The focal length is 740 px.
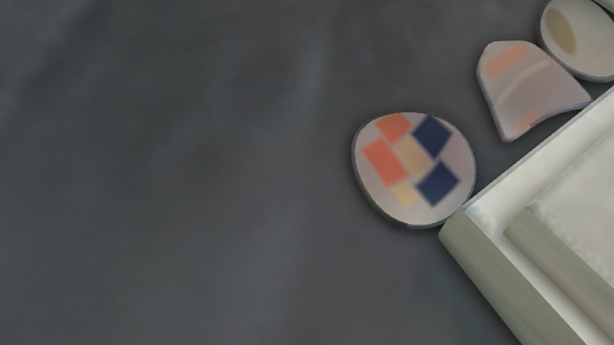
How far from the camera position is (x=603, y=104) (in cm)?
35.5

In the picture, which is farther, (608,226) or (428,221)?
(428,221)

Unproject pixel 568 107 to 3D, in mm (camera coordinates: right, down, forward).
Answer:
(149, -37, 415)

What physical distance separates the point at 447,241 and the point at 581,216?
0.08 meters

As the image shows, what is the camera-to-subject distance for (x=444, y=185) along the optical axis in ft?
1.24

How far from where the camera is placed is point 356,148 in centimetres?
38.1

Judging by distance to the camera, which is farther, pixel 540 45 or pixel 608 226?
pixel 540 45

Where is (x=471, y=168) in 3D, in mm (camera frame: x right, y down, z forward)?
(87, -2, 385)

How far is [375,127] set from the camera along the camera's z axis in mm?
389

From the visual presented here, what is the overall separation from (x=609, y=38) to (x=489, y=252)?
20.4 cm

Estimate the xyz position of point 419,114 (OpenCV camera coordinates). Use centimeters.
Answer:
(6.1, -3.1, 39.8)

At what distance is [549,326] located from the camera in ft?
1.01

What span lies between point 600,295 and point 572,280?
13 millimetres

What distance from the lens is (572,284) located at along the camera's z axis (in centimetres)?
29.5

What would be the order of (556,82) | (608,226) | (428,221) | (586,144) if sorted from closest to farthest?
(608,226) → (586,144) → (428,221) → (556,82)

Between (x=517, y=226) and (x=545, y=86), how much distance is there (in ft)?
0.48

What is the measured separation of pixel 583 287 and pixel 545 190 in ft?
0.14

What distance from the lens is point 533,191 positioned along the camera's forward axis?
0.32 meters

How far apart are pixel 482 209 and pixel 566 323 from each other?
0.192 feet

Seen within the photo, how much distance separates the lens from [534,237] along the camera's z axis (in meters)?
0.30

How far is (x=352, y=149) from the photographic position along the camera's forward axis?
382 mm

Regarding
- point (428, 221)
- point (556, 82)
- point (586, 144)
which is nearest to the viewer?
point (586, 144)
